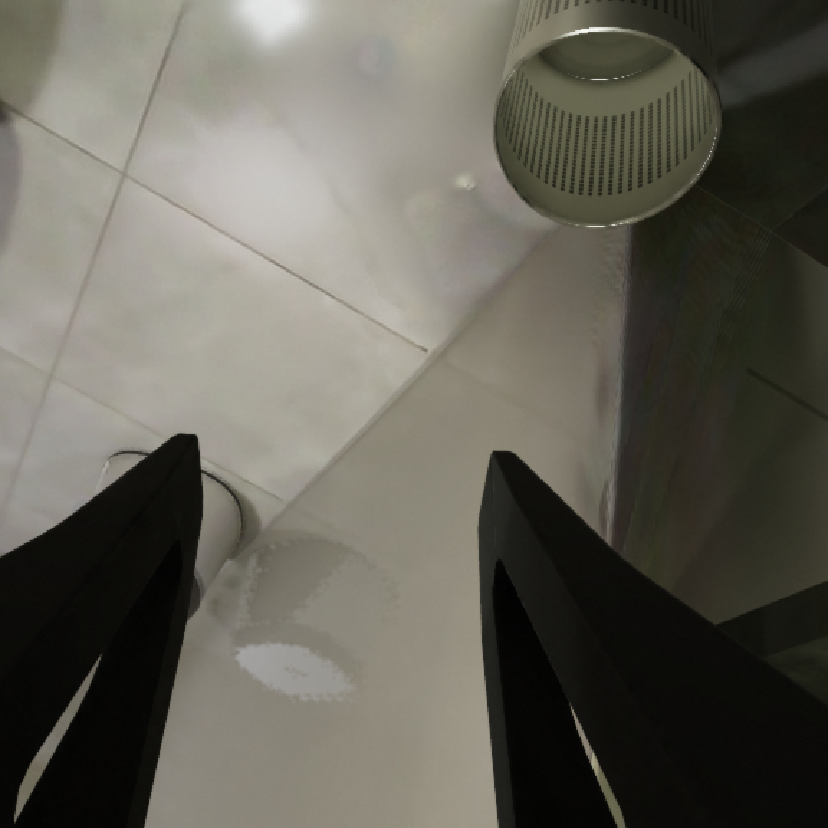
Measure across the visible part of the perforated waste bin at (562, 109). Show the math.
Physical span ≈ 20.7 cm
Edge pixels: (493, 115), (722, 115)
Span in pixels = 722 - 493 = 229 px
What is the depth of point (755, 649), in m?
0.519
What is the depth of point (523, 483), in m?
0.100
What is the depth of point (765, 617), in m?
0.525
